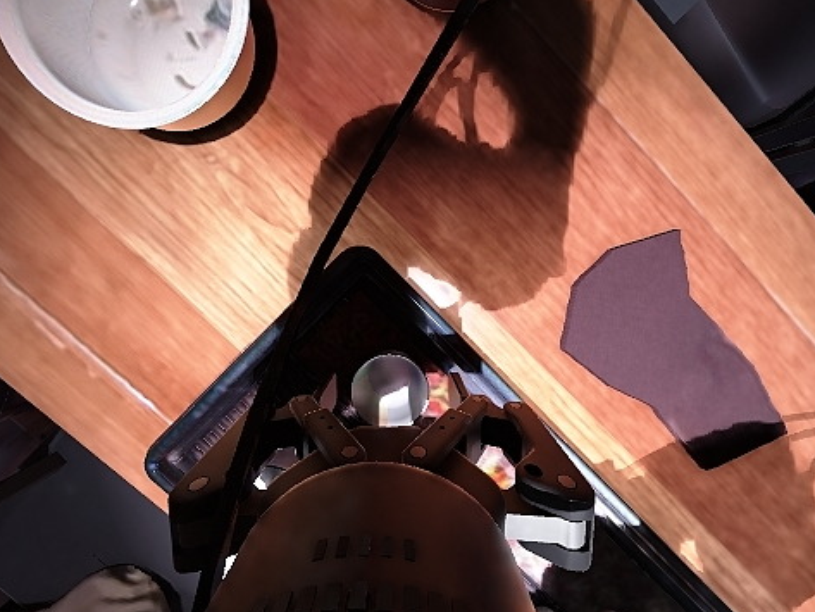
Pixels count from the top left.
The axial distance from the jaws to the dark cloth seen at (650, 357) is 6.0 centimetres.
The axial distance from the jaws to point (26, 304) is 6.1 centimetres.
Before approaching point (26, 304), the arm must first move 36.2 centimetres left and 4.8 centimetres up.
